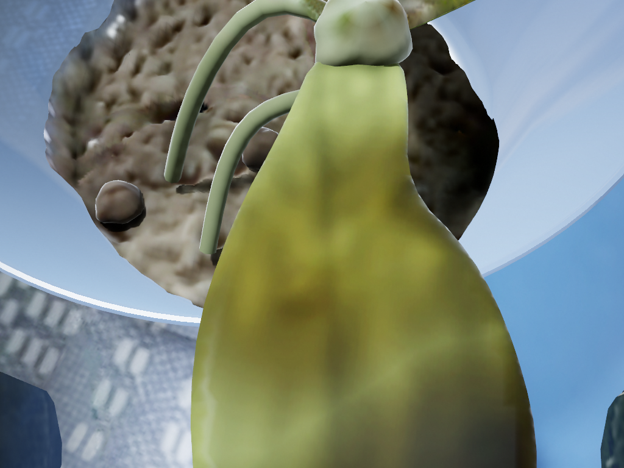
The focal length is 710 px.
With respect to the gripper tips, the lateral displacement of the green plant at <359, 354> is 0.5 centimeters right.
The Euclidean distance from the gripper fingertips to point <454, 379> is 2.2 centimeters.
From the lens, the green plant at <359, 354> is about 9.8 centimeters away.
Seen from the wrist camera, the soil crumb at <113, 198> is offset from the fingertips by 5.6 centimeters left.
For the fingertips to be even with the soil crumb at <113, 198>, the arm must advance 11.3 centimeters.
Lining my fingers up with point <72, 409> takes a sideways move of 6.6 centimeters left.
The gripper's vertical error to point <320, 60>, expressed in its own frame, is 2.1 centimeters up.
Measured along the approach axis, the fingertips are short of point <72, 409> by 8.7 centimeters.
